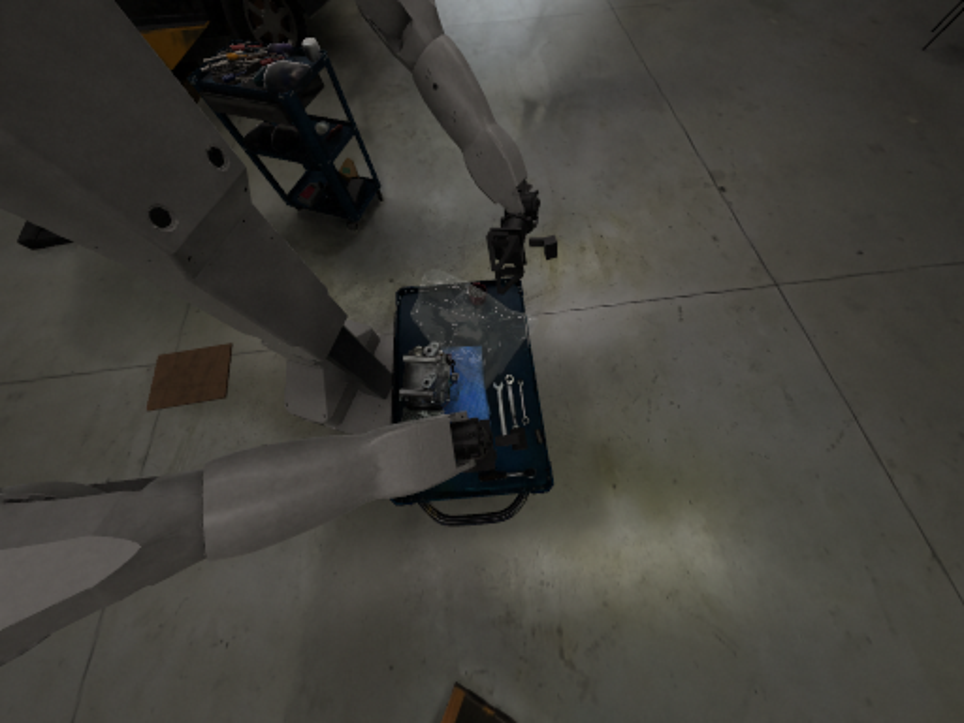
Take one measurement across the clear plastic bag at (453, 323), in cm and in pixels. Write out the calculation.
Actual size ~ 35.1 cm
Endpoints: (414, 303), (513, 355)
Apparent size = sqrt((513 - 414)**2 + (355 - 303)**2) = 112 px
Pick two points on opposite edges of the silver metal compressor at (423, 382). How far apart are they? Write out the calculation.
Actual size ~ 13.8 cm
Endpoints: (402, 382), (457, 382)
Apparent size = 457 - 402 = 55 px
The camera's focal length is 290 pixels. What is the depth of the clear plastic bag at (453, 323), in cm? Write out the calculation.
Depth = focal length * actual size / apparent size = 290 * 35.1 / 112 = 90.9 cm
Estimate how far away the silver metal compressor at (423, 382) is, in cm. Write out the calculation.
Depth = focal length * actual size / apparent size = 290 * 13.8 / 55 = 72.8 cm
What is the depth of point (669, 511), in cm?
135.7
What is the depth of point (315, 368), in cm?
116.4
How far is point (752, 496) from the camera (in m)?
1.366
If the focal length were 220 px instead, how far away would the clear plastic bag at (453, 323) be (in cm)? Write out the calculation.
Depth = focal length * actual size / apparent size = 220 * 35.1 / 112 = 68.9 cm
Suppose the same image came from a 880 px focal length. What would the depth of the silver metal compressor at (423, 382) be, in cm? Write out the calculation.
Depth = focal length * actual size / apparent size = 880 * 13.8 / 55 = 220.8 cm
